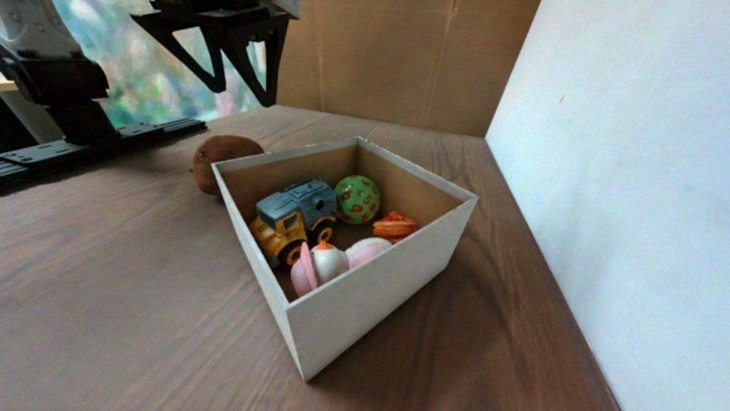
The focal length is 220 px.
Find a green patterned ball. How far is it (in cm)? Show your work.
Location: (361, 192)
Edge pixels: (356, 175), (357, 223)
Size in pixels = √((357 − 356)² + (223 − 175)²) = 48 px
Physical size ≈ 6.2 cm
Distance from the camera = focal length × physical size / size in pixels = 220 × 6.2 / 48 = 28.4 cm
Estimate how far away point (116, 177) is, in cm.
35.7
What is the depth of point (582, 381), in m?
0.175
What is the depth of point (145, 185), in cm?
34.6
